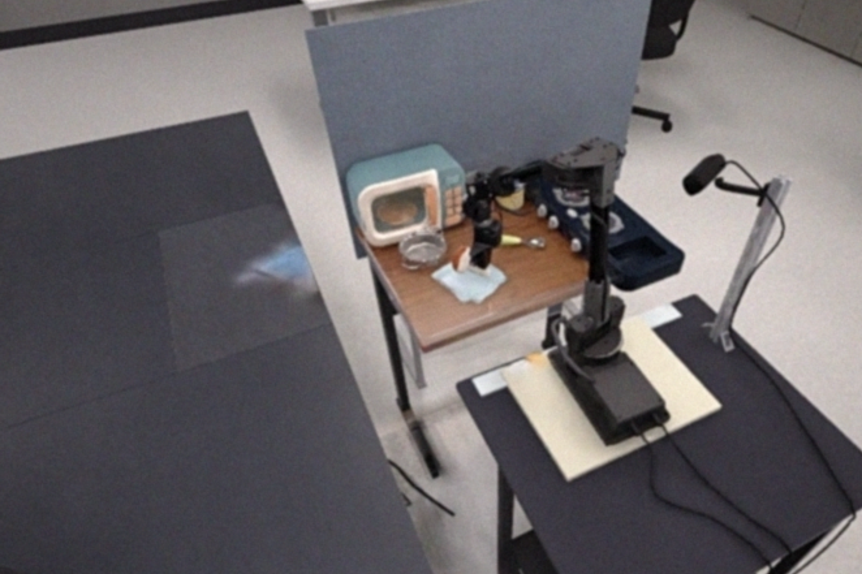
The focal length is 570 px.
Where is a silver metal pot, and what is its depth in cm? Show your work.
Location: (421, 244)
Edge pixels: (402, 255), (446, 244)
Span in the image = √((446 − 402)² + (255 − 244)²) = 45 px
Real span ≈ 9.7 cm
Depth = focal length × real span ÷ span in the image = 570 × 9.7 ÷ 45 = 122.9 cm
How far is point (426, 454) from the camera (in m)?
1.630
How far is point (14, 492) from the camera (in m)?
0.796
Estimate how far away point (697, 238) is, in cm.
235.8
